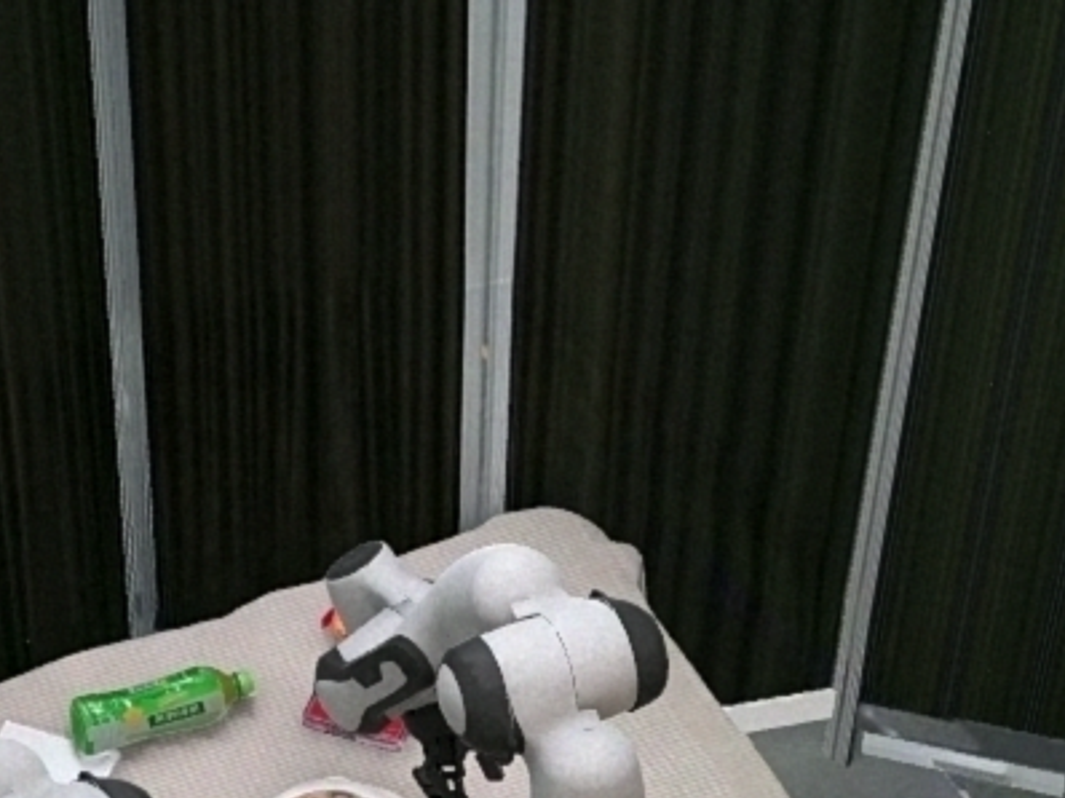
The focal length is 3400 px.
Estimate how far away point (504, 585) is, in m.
3.170
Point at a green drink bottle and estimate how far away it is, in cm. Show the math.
Pixel: (151, 716)
Edges: (72, 729), (240, 686)
Span in the image = √((240 − 72)² + (729 − 686)²) = 173 px
Real span ≈ 20.3 cm
Distance from the camera = focal length × real span ÷ span in the image = 3400 × 20.3 ÷ 173 = 399.0 cm
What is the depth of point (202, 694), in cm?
394.9
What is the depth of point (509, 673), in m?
3.092
